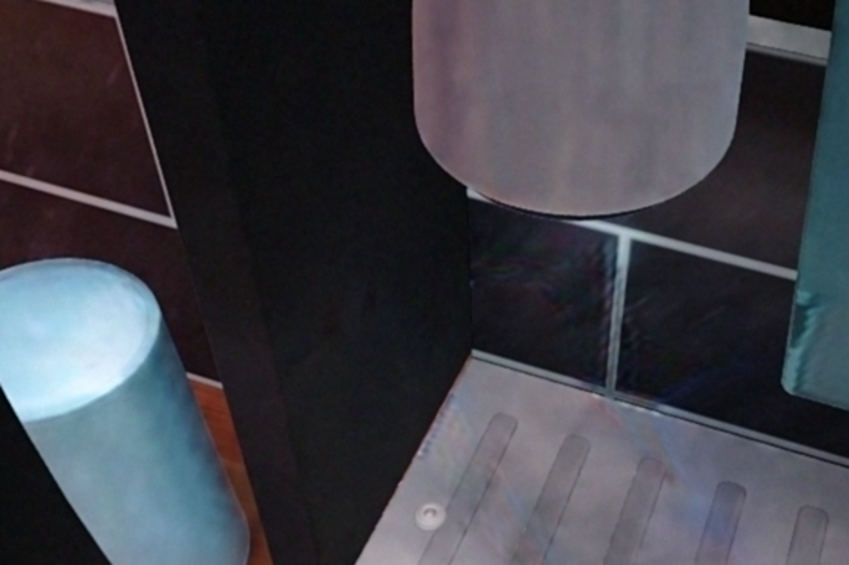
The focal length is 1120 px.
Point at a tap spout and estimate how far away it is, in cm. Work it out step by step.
Location: (536, 85)
Edge pixels: (413, 3), (748, 16)
Size in pixels = sqrt((748 - 413)^2 + (16 - 3)^2) = 335 px
Real size: about 3.2 cm
Depth = focal length * real size / size in pixels = 1120 * 3.2 / 335 = 10.7 cm
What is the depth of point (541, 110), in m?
0.103
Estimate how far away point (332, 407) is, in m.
0.198
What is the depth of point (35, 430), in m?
0.172
